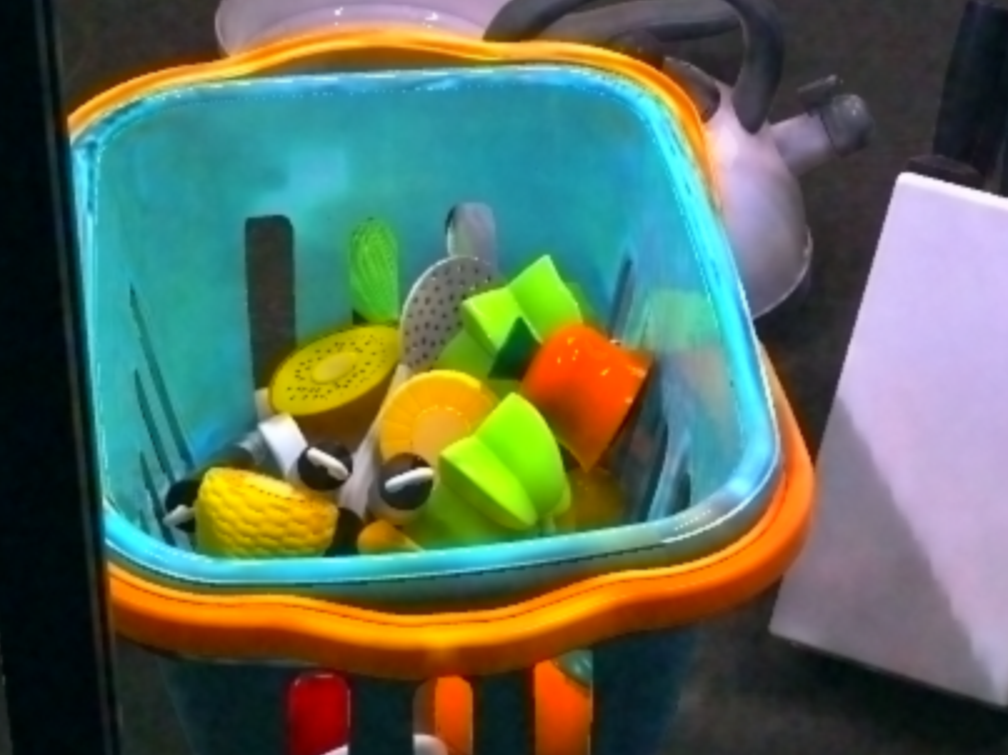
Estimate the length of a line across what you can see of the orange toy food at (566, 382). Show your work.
Actual size ≈ 4.2 cm
Edges: (502, 347), (630, 417)
Size in the image = sqrt((630 - 502)^2 + (417 - 347)^2) = 146 px
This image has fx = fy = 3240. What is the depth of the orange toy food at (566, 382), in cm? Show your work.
Distance from the camera = focal length * actual size / size in the image = 3240 * 4.2 / 146 = 93.2 cm
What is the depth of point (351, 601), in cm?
77.7
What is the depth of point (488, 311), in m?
0.95
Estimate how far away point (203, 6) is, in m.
1.26
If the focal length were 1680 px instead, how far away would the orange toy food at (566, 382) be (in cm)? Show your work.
Distance from the camera = focal length * actual size / size in the image = 1680 * 4.2 / 146 = 48.3 cm
